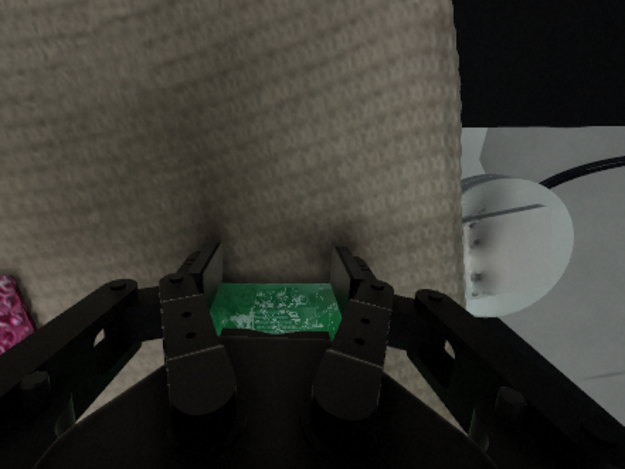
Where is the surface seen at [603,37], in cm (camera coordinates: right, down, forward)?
(17.6, -12.3, 18.8)

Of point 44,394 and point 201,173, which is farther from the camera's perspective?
point 201,173

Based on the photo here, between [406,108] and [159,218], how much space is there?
13.2 cm

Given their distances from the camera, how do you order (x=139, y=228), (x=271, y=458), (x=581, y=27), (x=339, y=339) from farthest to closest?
(x=581, y=27), (x=139, y=228), (x=339, y=339), (x=271, y=458)

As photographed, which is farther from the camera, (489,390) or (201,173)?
(201,173)

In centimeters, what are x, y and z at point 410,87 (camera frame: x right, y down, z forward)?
(4.4, -6.9, 13.3)

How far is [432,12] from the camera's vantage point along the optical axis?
0.405 ft

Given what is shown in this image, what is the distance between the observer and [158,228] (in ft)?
0.47

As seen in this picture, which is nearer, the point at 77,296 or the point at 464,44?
the point at 77,296

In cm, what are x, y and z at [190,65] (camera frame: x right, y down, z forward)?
(-5.6, -7.7, 11.9)

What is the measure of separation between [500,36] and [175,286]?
328 millimetres

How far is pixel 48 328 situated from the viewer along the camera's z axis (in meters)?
0.08

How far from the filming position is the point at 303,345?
3.29 inches

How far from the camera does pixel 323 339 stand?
8.7 centimetres

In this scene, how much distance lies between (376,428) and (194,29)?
151 mm

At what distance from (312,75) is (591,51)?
0.20 meters

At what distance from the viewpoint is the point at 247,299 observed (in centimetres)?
15.8

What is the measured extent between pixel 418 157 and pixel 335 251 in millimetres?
61

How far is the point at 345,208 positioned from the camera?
15.1 cm

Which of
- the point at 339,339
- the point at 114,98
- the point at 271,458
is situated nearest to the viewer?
the point at 271,458

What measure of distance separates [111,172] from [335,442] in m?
0.14

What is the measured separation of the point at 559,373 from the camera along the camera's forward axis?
0.49m

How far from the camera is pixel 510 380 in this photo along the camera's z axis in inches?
3.13
